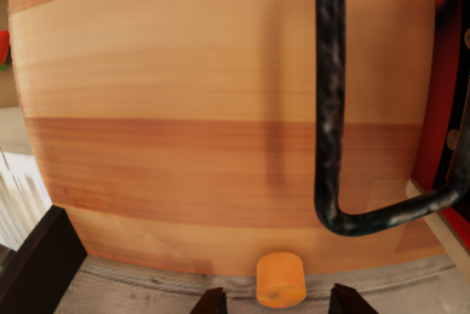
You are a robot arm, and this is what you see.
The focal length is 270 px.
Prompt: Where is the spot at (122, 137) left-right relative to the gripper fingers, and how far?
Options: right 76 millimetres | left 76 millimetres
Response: left 76 millimetres

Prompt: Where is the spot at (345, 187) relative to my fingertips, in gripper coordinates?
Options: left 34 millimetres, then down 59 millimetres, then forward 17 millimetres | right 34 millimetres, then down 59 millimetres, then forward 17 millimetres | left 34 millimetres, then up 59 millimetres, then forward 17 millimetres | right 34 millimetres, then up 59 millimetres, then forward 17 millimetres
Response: right 34 millimetres, then up 59 millimetres, then forward 17 millimetres

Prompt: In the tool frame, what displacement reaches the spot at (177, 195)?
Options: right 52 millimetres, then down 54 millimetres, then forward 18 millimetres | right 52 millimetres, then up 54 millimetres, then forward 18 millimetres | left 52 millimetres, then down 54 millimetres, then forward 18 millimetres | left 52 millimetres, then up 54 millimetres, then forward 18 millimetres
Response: left 52 millimetres, then up 54 millimetres, then forward 18 millimetres

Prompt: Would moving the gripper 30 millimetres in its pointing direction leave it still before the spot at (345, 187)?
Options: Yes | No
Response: No

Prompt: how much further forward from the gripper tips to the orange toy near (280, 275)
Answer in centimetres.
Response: 1.5 centimetres

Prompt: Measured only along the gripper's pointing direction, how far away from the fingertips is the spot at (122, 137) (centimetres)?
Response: 0.7 centimetres

